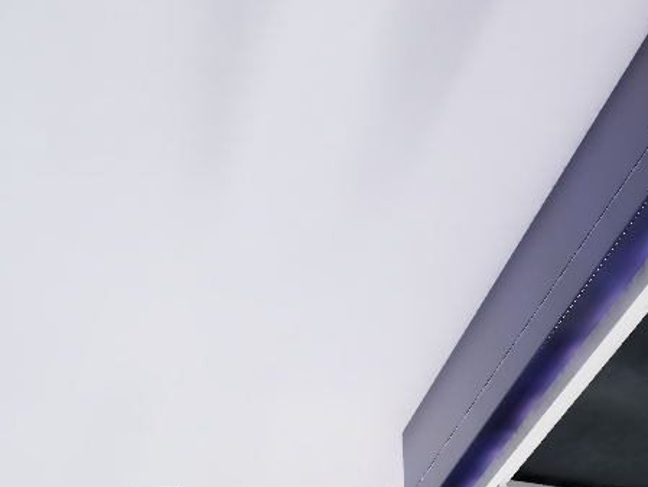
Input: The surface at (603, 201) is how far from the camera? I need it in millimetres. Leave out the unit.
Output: 161
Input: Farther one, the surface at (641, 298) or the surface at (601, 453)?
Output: surface at (601, 453)
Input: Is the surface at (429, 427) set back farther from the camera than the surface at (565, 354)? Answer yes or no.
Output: yes
